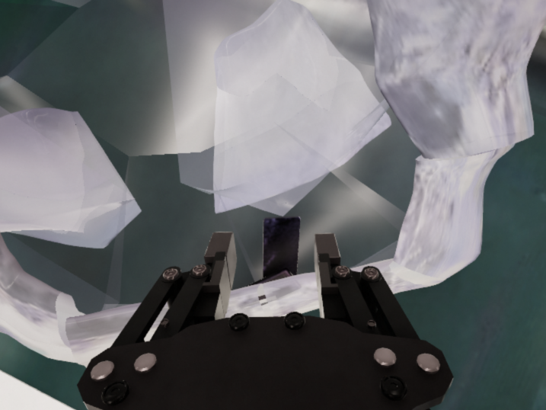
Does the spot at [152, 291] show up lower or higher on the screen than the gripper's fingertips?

Lower.

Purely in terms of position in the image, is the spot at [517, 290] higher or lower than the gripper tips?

Lower.

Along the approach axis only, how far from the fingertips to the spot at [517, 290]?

Approximately 2.1 centimetres.

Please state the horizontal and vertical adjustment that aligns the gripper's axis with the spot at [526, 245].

Right by 13.7 centimetres, then down by 2.3 centimetres.

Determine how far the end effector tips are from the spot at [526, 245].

Approximately 14.4 centimetres.

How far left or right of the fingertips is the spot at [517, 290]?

Right by 13.0 centimetres.

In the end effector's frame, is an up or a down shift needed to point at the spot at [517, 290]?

Down.

